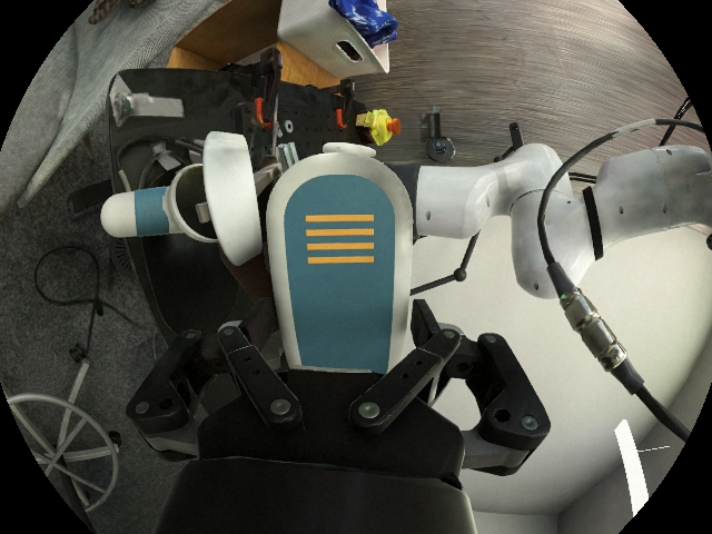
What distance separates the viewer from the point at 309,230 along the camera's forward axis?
127mm

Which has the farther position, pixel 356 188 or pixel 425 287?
pixel 425 287

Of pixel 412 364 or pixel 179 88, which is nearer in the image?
pixel 412 364

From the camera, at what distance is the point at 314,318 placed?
14.2cm

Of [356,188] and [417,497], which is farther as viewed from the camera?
[356,188]

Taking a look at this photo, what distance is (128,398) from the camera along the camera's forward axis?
0.670 m

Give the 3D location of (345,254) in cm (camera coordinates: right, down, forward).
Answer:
(-0.5, -0.7, 13.2)

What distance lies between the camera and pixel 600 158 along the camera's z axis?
0.507 metres

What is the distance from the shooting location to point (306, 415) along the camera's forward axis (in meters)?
0.069

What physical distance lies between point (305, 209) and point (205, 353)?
85mm

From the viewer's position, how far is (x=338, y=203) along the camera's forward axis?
12.5cm

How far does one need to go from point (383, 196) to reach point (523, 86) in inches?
34.08

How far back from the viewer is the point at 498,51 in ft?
1.790

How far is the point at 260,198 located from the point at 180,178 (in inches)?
3.09

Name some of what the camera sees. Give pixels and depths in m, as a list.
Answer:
- white basket [317,31]: 0.365 m
- clamp [272,60]: 0.234 m

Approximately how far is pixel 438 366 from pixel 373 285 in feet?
0.207

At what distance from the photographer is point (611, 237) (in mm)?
204

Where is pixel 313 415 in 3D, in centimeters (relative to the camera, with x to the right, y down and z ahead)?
(-1.3, 4.5, 6.9)
